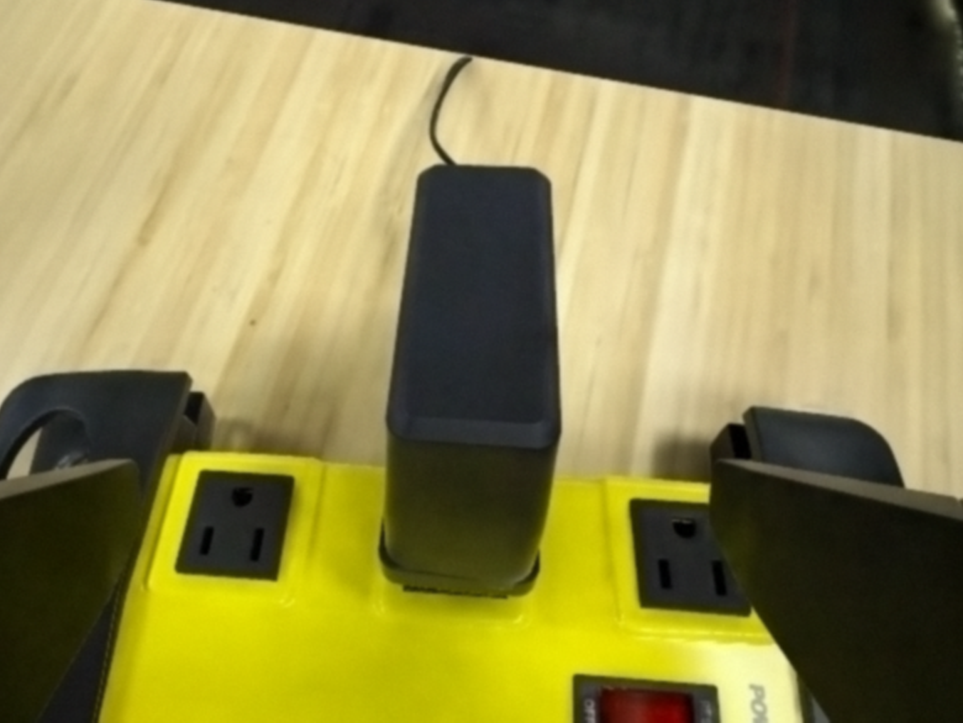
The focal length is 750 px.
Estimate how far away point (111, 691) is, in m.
0.18
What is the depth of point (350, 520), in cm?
19.7
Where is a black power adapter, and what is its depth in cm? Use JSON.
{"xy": [489, 471], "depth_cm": 13.1}
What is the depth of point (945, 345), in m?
0.25
